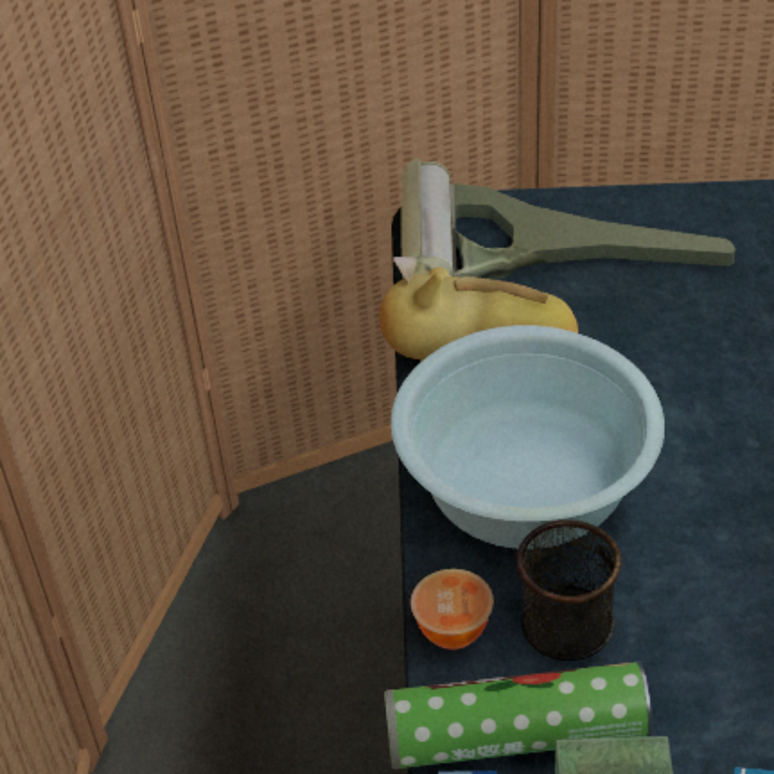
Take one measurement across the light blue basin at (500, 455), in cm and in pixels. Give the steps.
Physical size: about 24.7 cm
Edge pixels: (442, 511), (606, 346)
Size in the image = sqrt((606 - 442)^2 + (511 - 346)^2) = 233 px
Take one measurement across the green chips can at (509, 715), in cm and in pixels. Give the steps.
Physical size: about 22.1 cm
Edge pixels: (396, 729), (649, 698)
Size in the image = sqrt((649 - 396)^2 + (729 - 698)^2) = 255 px
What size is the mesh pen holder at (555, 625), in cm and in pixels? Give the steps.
Physical size: about 13.5 cm
Edge pixels: (568, 518), (568, 660)
Size in the image = 660 - 518 = 142 px
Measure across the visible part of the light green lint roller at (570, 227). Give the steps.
Physical size: about 38.6 cm
Edge pixels: (402, 215), (727, 240)
Size in the image = sqrt((727 - 402)^2 + (240 - 215)^2) = 326 px
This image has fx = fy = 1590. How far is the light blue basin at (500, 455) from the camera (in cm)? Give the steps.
Depth = focal length * physical size / size in the image = 1590 * 24.7 / 233 = 168.6 cm
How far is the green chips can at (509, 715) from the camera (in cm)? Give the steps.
Depth = focal length * physical size / size in the image = 1590 * 22.1 / 255 = 137.8 cm
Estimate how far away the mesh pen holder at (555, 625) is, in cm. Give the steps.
Depth = focal length * physical size / size in the image = 1590 * 13.5 / 142 = 151.2 cm
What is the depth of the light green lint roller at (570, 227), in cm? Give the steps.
Depth = focal length * physical size / size in the image = 1590 * 38.6 / 326 = 188.3 cm
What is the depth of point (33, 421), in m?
1.895
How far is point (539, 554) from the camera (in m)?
1.497
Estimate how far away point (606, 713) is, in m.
1.386
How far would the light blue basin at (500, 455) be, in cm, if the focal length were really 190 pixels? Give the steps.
Depth = focal length * physical size / size in the image = 190 * 24.7 / 233 = 20.1 cm
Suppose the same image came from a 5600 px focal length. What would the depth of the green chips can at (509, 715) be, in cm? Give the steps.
Depth = focal length * physical size / size in the image = 5600 * 22.1 / 255 = 485.3 cm
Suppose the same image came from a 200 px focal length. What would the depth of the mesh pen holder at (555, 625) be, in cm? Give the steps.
Depth = focal length * physical size / size in the image = 200 * 13.5 / 142 = 19.0 cm
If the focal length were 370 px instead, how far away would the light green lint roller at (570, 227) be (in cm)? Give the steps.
Depth = focal length * physical size / size in the image = 370 * 38.6 / 326 = 43.8 cm
